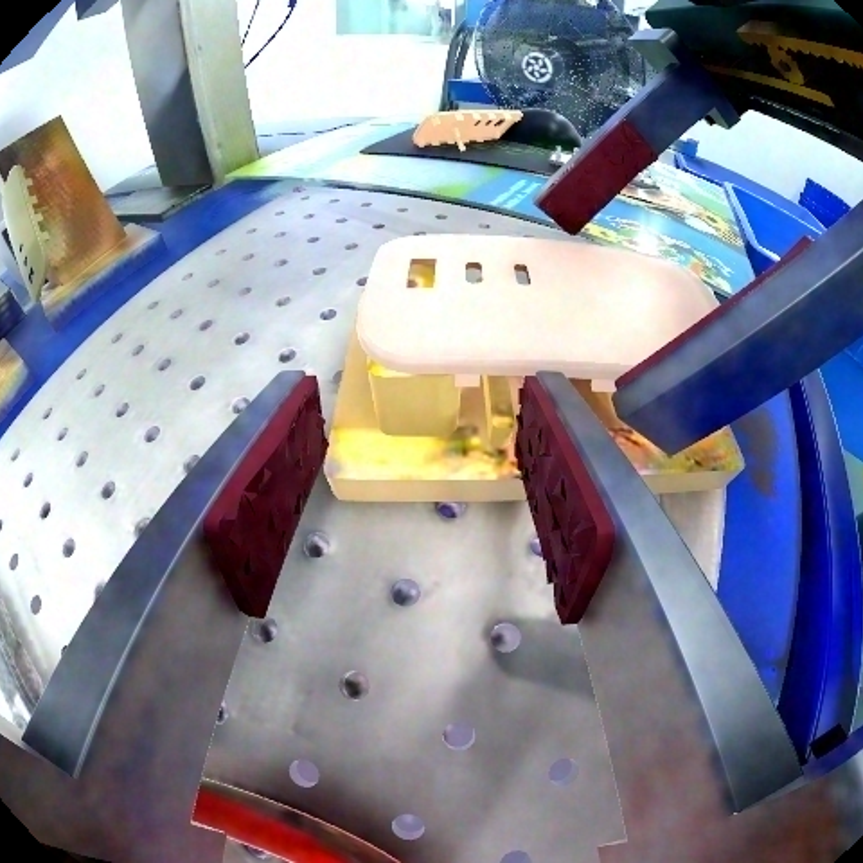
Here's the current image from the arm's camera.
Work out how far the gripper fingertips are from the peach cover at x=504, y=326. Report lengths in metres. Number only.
0.024
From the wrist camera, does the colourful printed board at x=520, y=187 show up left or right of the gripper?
right
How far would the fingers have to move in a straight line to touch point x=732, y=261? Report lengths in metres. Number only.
0.240
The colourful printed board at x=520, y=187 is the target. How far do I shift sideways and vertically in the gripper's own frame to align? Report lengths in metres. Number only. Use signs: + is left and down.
[-0.056, -0.059]
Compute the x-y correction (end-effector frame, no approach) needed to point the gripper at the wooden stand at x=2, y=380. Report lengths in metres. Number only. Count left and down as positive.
[0.232, 0.000]
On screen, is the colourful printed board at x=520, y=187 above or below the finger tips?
above
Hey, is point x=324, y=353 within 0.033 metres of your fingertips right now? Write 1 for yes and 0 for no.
0
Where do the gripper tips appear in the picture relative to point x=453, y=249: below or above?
below
